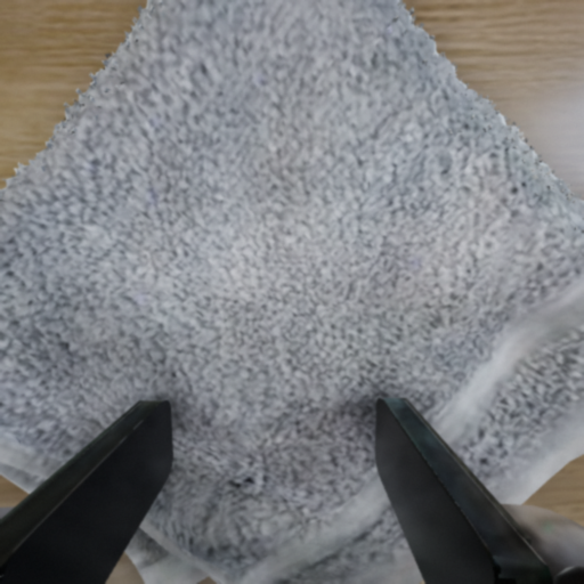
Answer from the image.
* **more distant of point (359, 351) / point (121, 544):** point (359, 351)
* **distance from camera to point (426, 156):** 64 mm
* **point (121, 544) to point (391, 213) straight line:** 97 mm
